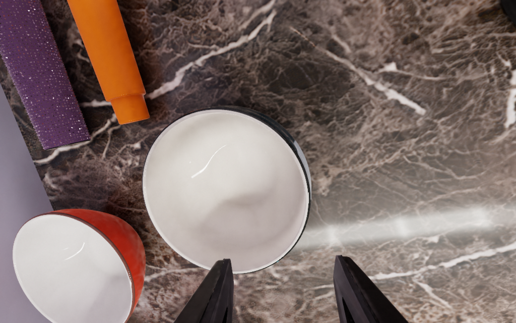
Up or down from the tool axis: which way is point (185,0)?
In the gripper's own frame, the vertical direction toward point (185,0) is up.
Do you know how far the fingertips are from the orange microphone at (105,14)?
0.209m in a straight line.
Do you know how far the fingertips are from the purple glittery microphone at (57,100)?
0.226m in a straight line.
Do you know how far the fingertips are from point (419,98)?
0.161m in a straight line.
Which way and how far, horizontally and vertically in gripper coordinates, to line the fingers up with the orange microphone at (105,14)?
It's 0.126m left and 0.092m up in the gripper's frame.
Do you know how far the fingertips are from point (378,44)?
0.167m in a straight line.
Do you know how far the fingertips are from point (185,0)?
0.206m in a straight line.
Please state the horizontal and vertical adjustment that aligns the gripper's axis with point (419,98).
Aligning the claw with point (419,98) in the gripper's frame takes 0.103m right and 0.039m up.
